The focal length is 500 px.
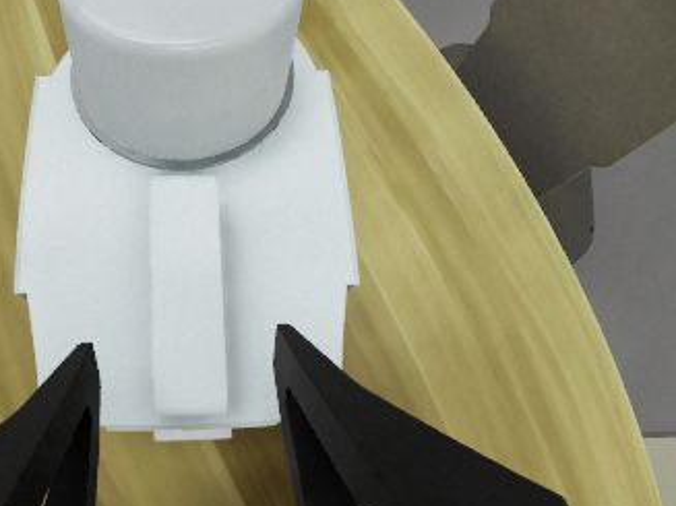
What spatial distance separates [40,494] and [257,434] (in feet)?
0.811

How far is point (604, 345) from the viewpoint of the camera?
38.5cm

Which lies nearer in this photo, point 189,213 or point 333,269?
point 189,213

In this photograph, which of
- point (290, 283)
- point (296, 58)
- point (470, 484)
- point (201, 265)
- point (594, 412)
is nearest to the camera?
point (470, 484)

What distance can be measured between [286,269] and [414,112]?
26.3 cm

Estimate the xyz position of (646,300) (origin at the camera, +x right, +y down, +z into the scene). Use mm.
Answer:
(988, 176, 1383)

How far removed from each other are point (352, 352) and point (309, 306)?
171 mm

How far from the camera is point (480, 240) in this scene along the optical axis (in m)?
0.372

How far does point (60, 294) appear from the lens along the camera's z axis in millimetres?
138

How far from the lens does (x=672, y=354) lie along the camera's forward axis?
1.375m

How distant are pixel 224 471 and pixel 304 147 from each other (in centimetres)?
21.2

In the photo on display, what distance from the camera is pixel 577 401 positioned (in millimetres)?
365

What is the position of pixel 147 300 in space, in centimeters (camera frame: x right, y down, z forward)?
(-5.9, 1.6, 14.6)

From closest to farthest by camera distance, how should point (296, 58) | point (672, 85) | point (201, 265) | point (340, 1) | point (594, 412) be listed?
point (201, 265), point (296, 58), point (672, 85), point (594, 412), point (340, 1)

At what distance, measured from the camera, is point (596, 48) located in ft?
1.133

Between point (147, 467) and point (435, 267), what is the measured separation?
0.767ft

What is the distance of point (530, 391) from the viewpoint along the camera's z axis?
1.163ft

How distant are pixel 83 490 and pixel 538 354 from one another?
1.143 feet

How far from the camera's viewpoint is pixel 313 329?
0.522 ft

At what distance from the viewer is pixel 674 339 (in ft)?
4.563

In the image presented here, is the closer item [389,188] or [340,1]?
[389,188]

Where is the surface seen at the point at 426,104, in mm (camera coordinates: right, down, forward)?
(76, -118, 390)
